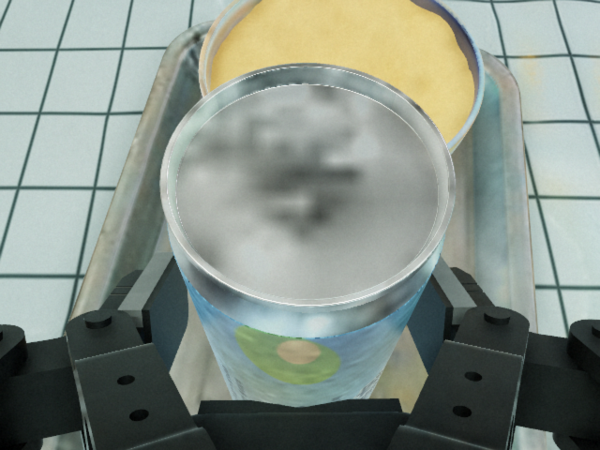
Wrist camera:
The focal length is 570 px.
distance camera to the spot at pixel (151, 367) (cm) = 8.5
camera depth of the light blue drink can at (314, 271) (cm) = 9.3
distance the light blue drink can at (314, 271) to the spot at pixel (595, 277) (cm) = 20.7
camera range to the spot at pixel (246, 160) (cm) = 10.4
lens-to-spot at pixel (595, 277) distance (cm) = 25.4
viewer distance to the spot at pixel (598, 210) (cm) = 27.1
